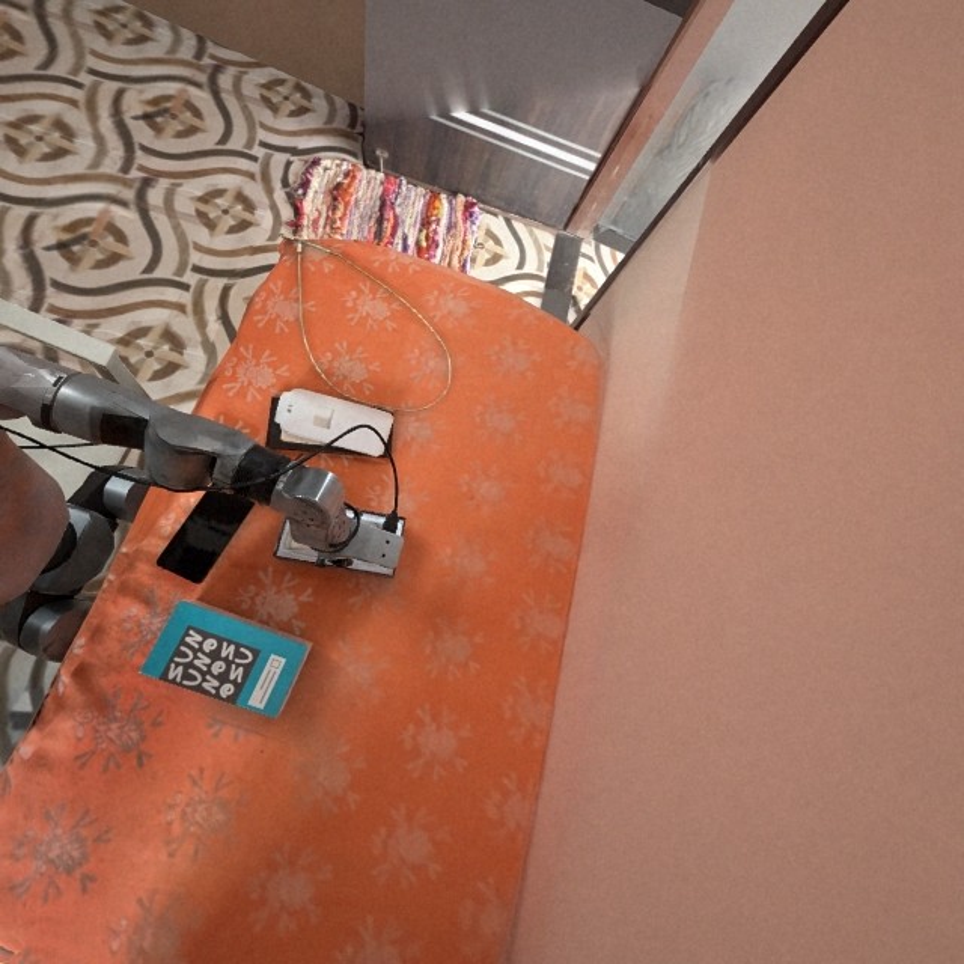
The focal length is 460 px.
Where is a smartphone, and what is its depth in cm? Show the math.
Position in the image: (228, 517)
Endpoints: (185, 520), (225, 547)
Span in the image = √((225 − 185)² + (547 − 520)²) = 48 px
Real span ≈ 7.3 cm
Distance = focal length × real span / span in the image = 460 × 7.3 / 48 = 70.0 cm
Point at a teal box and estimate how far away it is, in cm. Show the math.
Position in the image: (223, 646)
Endpoints: (160, 634), (295, 682)
Span in the image = √((295 − 160)² + (682 − 634)²) = 143 px
Real span ≈ 18.8 cm
Distance = focal length × real span / span in the image = 460 × 18.8 / 143 = 60.5 cm
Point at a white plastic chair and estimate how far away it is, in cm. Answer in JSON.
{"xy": [103, 353], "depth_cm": 84.3}
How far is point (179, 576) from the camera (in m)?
0.69
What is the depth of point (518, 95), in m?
1.56
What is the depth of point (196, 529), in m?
0.71
